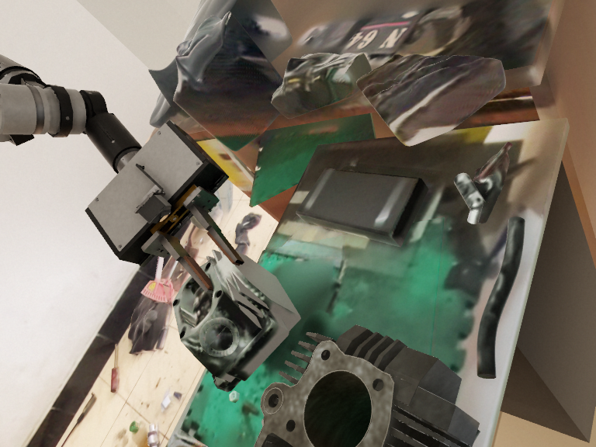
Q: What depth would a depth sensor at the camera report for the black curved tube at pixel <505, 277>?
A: 355 mm
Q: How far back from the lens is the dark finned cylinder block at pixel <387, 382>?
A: 274 mm
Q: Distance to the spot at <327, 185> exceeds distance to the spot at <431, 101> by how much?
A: 185 mm
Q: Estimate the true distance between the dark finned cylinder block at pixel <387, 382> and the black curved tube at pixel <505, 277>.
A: 156 mm
